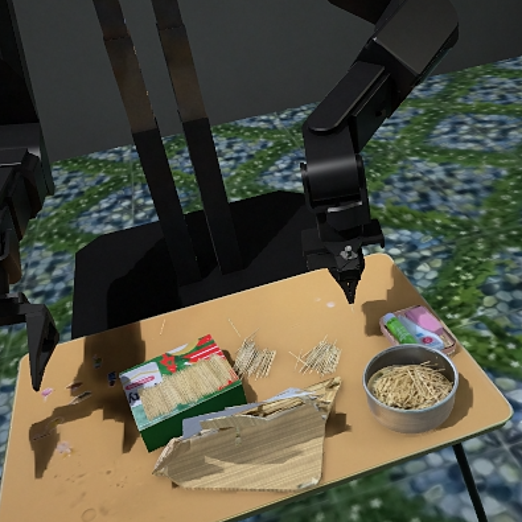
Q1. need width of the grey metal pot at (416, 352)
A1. approx. 11.1 cm

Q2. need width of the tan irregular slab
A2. approx. 10.4 cm

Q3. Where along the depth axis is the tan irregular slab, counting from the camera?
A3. approx. 74.3 cm

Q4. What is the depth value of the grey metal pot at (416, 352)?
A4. approx. 77.8 cm

